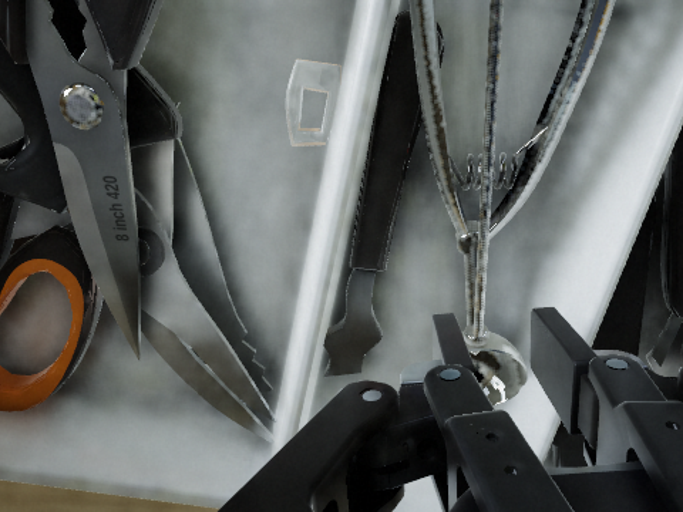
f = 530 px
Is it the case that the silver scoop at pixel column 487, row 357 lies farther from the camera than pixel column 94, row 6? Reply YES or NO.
YES.

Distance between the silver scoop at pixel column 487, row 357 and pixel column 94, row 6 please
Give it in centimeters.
20

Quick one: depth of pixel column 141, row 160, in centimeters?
19

